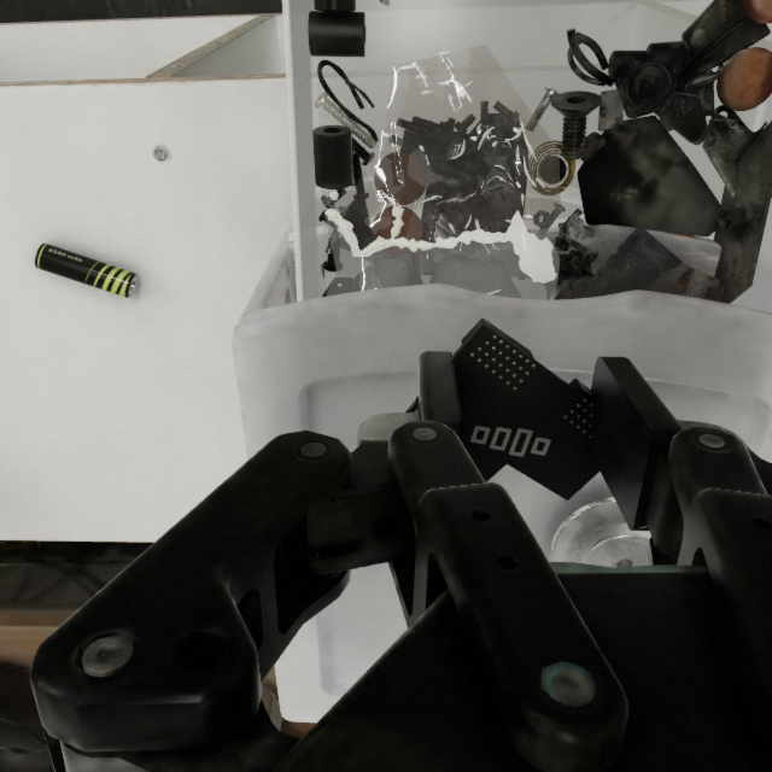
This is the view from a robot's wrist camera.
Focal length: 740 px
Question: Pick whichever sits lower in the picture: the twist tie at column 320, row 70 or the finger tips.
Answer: The finger tips.

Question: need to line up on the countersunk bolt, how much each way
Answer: 1 in to the right, 2 in up.

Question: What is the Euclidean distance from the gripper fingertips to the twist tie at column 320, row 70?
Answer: Approx. 5 in.

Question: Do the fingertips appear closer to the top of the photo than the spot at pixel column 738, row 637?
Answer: Yes.

